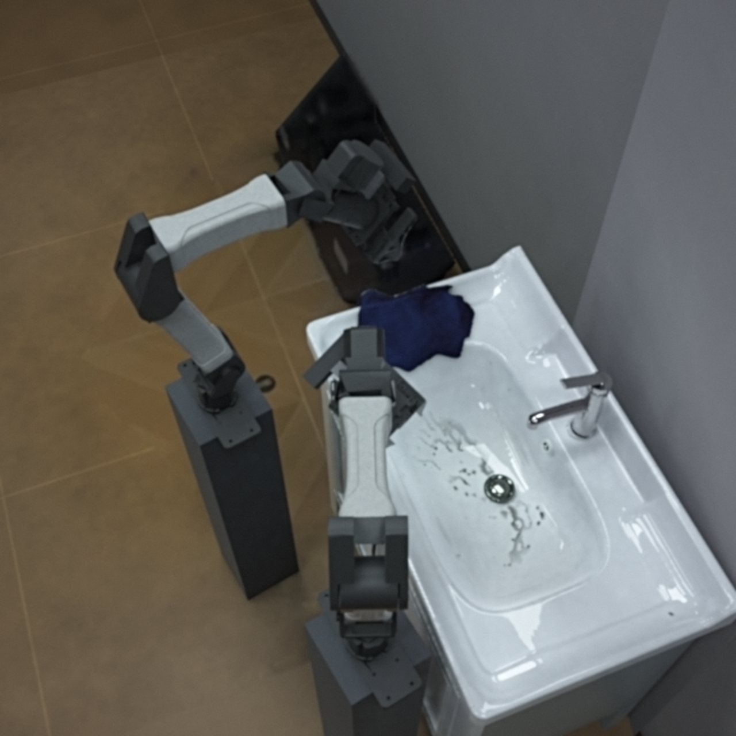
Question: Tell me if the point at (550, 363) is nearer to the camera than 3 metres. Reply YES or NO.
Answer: YES.

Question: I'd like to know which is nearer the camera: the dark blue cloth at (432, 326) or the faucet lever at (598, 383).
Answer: The faucet lever.

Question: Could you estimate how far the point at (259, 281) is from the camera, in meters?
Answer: 2.80 metres.

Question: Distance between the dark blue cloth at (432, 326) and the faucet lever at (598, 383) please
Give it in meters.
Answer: 0.37 metres.

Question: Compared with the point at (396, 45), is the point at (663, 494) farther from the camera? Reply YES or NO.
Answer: NO.

